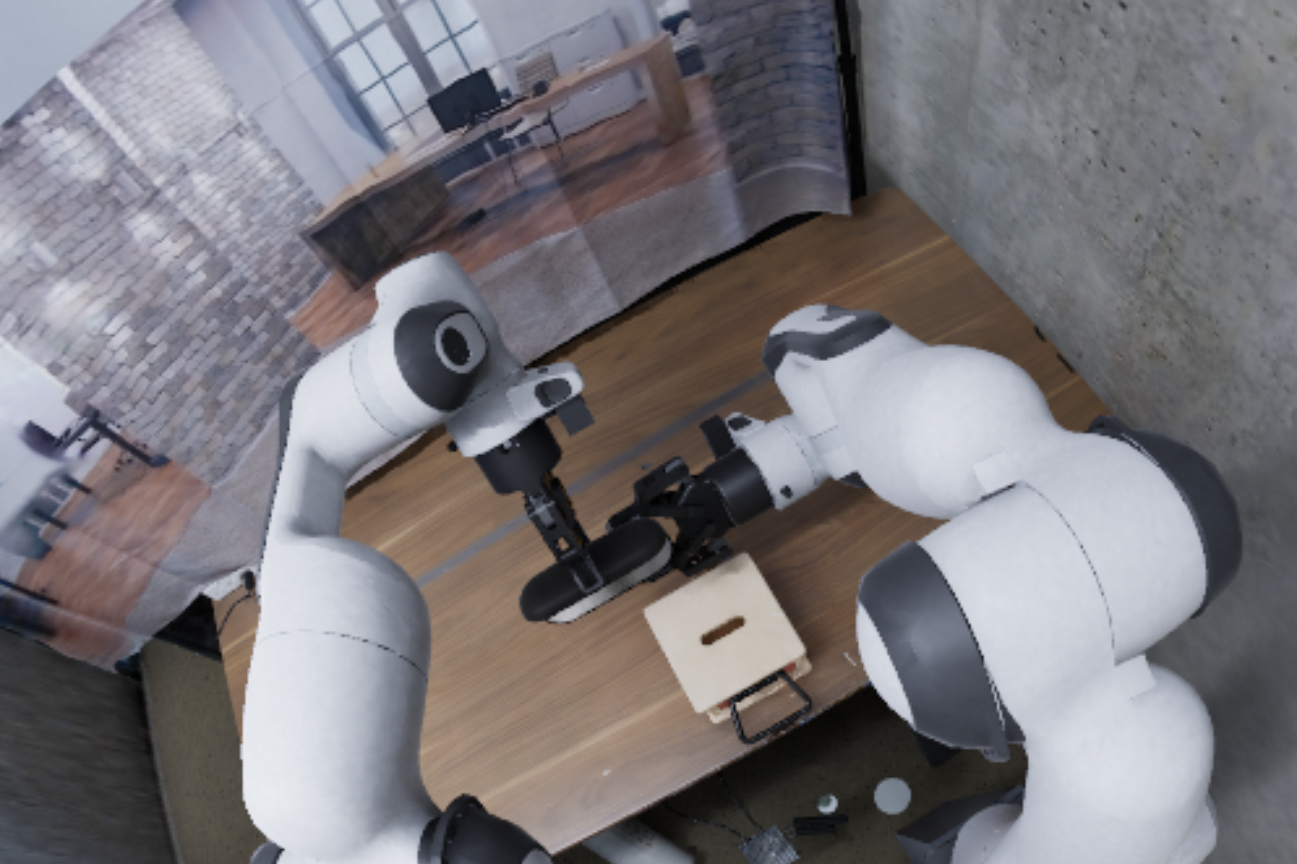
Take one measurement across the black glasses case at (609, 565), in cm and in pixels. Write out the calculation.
True size ≈ 16.1 cm
Edges: (524, 616), (667, 532)
Apparent size = √((667 − 524)² + (616 − 532)²) = 166 px
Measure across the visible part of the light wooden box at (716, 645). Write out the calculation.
True size ≈ 15.0 cm
Edges: (673, 670), (782, 608)
Apparent size = √((782 − 673)² + (670 − 608)²) = 125 px
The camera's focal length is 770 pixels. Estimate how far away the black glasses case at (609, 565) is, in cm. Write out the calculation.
Distance from the camera = focal length × true size / apparent size = 770 × 16.1 / 166 = 74.7 cm
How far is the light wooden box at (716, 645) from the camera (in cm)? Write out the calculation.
Distance from the camera = focal length × true size / apparent size = 770 × 15.0 / 125 = 92.4 cm
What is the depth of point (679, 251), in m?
1.147
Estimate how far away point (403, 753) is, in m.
0.377
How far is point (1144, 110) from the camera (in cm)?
66.9
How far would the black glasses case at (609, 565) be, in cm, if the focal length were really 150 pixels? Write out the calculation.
Distance from the camera = focal length × true size / apparent size = 150 × 16.1 / 166 = 14.5 cm
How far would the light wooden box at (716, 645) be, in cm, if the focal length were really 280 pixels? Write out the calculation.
Distance from the camera = focal length × true size / apparent size = 280 × 15.0 / 125 = 33.6 cm
